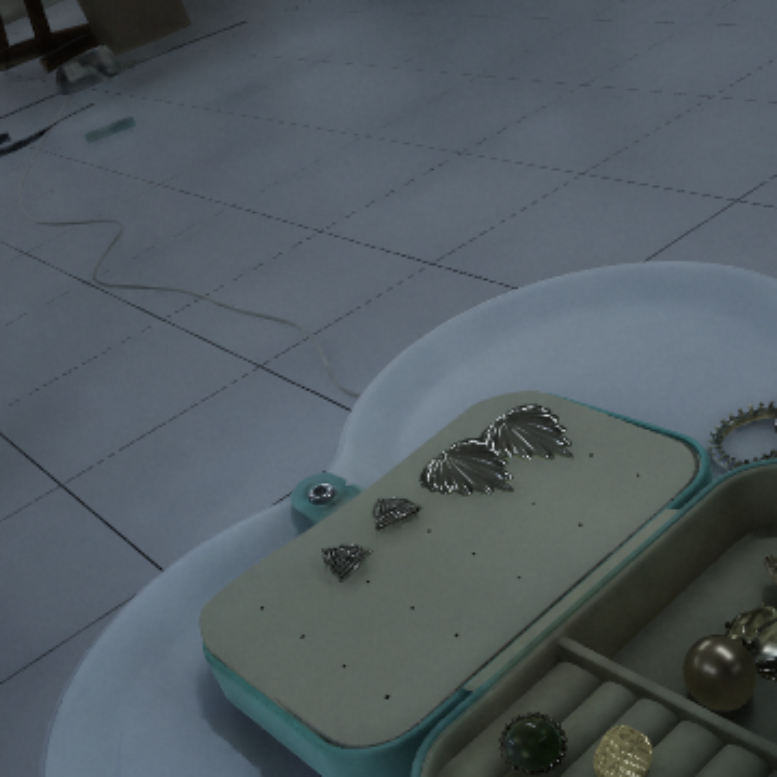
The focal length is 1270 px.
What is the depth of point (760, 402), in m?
0.451
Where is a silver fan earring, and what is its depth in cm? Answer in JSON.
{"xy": [529, 424], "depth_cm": 44.7}
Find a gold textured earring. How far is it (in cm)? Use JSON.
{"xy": [631, 750], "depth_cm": 30.8}
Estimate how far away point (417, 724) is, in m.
0.349
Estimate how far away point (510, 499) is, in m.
0.421
